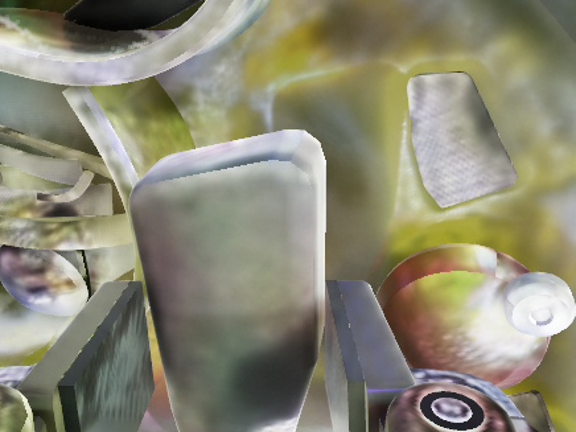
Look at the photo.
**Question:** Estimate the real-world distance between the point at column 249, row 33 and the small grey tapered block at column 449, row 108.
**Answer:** ~53 millimetres

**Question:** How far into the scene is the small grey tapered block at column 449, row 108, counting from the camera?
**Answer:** ~127 millimetres

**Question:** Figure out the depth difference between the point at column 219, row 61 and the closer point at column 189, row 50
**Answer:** ~41 millimetres

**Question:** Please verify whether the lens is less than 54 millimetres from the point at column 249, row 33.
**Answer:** no

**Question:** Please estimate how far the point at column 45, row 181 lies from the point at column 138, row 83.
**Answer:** ~49 millimetres

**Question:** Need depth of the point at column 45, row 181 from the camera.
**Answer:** ~156 millimetres

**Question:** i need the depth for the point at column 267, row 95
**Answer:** ~137 millimetres

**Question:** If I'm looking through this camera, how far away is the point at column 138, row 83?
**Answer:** ~132 millimetres

